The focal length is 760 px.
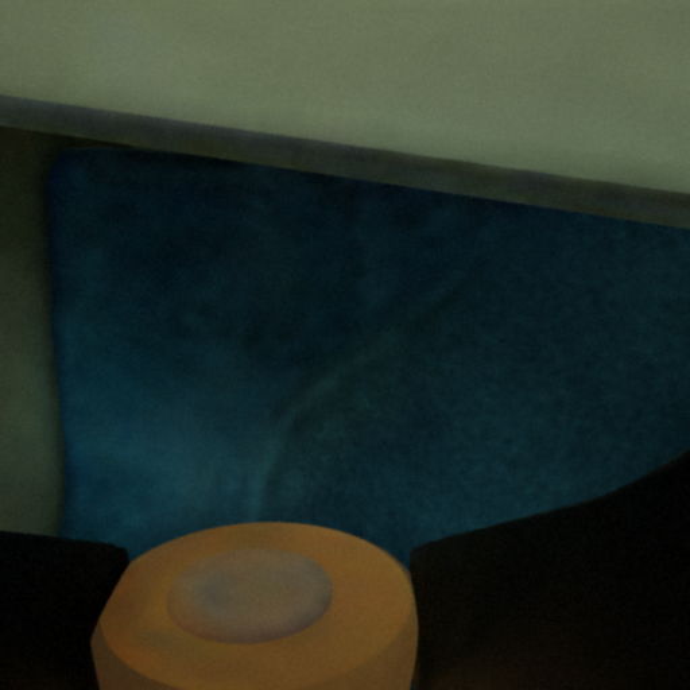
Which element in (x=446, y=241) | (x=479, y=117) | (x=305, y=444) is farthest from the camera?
(x=305, y=444)

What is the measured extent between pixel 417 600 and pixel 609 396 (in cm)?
4.1

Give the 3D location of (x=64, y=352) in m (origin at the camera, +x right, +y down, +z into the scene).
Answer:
(-0.041, 0.001, 0.111)

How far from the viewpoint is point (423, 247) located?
0.102m

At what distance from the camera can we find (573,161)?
0.054 metres

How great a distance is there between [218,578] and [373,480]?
1.63 inches

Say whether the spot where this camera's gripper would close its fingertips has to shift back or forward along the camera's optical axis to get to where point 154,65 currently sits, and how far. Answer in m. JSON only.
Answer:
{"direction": "back", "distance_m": 0.033}

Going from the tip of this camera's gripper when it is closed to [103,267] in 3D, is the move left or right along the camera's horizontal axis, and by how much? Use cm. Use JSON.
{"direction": "left", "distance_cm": 2.4}

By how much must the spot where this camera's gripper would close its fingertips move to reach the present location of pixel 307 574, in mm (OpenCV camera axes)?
(5, -2, -6)

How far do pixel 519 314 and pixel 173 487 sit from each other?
0.204 ft

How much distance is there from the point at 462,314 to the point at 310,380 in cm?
2.8

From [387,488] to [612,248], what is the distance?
50mm

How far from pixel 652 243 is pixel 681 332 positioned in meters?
0.013

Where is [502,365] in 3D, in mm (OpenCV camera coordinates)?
(22, 3, 106)

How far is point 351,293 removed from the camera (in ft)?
0.354

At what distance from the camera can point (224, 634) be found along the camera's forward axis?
0.245ft

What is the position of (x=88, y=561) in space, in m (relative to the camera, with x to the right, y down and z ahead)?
(-0.026, 0.022, 0.076)

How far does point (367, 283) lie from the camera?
0.351ft

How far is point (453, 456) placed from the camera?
11.2 centimetres

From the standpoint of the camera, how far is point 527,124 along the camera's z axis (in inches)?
2.13

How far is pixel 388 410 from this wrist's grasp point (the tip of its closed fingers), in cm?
3.5

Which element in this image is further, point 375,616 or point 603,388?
point 603,388

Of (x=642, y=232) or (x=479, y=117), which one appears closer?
(x=479, y=117)

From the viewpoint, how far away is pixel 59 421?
0.117m

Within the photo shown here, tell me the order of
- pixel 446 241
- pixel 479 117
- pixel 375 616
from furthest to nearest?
pixel 446 241
pixel 375 616
pixel 479 117

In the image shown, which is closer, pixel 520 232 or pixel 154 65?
pixel 154 65

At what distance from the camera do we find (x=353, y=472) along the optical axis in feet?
0.404
